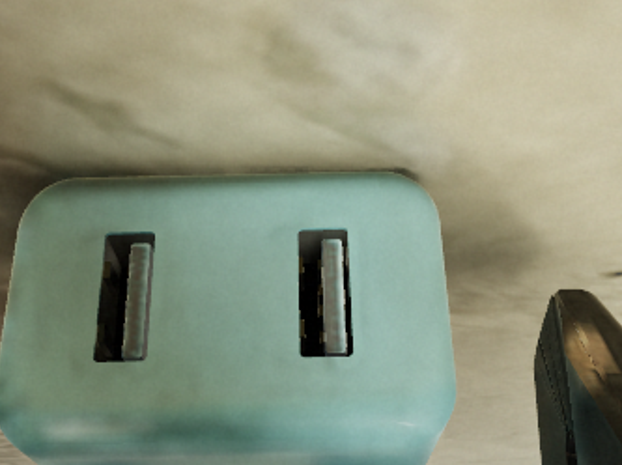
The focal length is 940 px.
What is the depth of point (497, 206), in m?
0.101
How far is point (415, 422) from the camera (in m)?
0.079
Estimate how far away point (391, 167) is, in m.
0.093
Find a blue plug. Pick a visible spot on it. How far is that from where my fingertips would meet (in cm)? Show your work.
Where the fingertips would meet: at (232, 337), depth: about 10.4 cm
Blue plug: at (309, 350), depth: about 9.1 cm
Ahead = object depth - fingertip depth = 9.1 - 10.4 = -1.3 cm
Right of the fingertips: about 0.8 cm
Down from the fingertips: about -0.2 cm
Total distance = sqrt(ahead^2 + right^2 + down^2) = sqrt((-1.3)^2 + 0.8^2 + (-0.2)^2) = 1.5 cm
